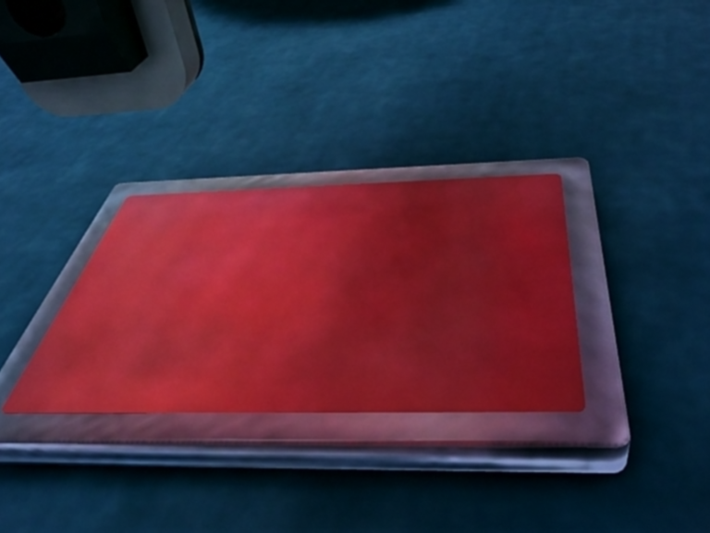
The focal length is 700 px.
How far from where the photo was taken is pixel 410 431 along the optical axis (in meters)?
0.123

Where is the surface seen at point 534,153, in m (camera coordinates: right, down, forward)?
(0.048, -0.030, 0.190)

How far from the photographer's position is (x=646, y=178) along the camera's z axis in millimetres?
175

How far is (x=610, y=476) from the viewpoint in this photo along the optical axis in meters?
0.121

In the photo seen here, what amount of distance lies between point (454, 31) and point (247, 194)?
0.363 feet

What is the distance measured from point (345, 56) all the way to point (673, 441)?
0.567 feet

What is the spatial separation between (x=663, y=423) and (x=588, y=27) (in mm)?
153

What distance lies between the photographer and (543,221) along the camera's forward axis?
0.156m

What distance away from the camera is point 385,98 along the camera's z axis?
223 millimetres

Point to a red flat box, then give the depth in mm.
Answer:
[479,368], 130 mm

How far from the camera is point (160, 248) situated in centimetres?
17.3

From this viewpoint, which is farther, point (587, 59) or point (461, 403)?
point (587, 59)

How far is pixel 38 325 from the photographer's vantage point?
0.526ft

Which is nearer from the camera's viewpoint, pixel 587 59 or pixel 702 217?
pixel 702 217

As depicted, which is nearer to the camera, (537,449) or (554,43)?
(537,449)

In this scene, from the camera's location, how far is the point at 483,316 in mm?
139

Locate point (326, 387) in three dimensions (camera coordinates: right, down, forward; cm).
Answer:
(-0.5, 2.3, 13.3)

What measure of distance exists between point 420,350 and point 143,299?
0.066 metres
